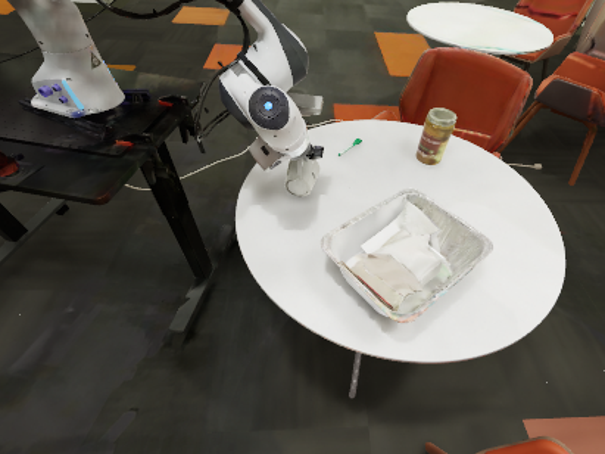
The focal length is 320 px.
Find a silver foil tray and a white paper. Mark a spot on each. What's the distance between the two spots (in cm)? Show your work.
Silver foil tray: pixel (461, 239), depth ≈ 76.7 cm
White paper: pixel (411, 236), depth ≈ 81.2 cm
Offset in the image plane ≈ 10.8 cm
Depth offset = 81.2 - 76.7 = 4.5 cm
Straight-line distance = √(offset in the image plane² + depth offset²) = √(10.8² + 4.5²) = 11.7 cm
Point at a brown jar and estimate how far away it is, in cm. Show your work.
Position in the image: (436, 146)
Edges: (427, 164), (439, 125)
Size in pixels = √((439 - 427)² + (164 - 125)²) = 41 px
Real size ≈ 13.0 cm
Distance = focal length · real size / size in pixels = 320 · 13.0 / 41 = 101.5 cm
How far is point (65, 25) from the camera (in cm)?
72.1
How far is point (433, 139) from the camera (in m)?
0.986
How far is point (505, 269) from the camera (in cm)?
80.1
